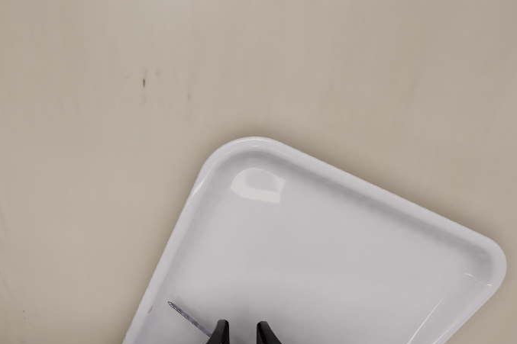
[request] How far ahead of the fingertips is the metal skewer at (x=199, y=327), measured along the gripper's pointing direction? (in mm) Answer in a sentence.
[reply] Along the tool axis, the metal skewer at (x=199, y=327) sits beyond the tool tip by 40 mm.
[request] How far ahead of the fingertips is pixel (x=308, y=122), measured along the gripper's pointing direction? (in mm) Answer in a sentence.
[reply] Along the tool axis, pixel (x=308, y=122) sits beyond the tool tip by 21 mm.
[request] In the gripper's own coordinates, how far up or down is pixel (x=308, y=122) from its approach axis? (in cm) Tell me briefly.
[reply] Move 11.3 cm up.
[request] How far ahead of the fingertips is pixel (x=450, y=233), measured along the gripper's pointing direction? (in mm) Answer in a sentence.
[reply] Along the tool axis, pixel (x=450, y=233) sits beyond the tool tip by 22 mm.
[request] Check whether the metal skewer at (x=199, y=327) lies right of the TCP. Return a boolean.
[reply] false
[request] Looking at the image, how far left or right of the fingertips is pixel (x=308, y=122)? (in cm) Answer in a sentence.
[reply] The off-center distance of pixel (x=308, y=122) from the gripper centerline is 3.5 cm right.
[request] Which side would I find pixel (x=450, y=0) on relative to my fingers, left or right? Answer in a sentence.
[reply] To bring the tool in line with pixel (x=450, y=0), nudge it right.
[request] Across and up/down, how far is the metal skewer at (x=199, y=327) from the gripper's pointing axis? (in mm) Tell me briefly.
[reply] Shift 26 mm left and 17 mm down.
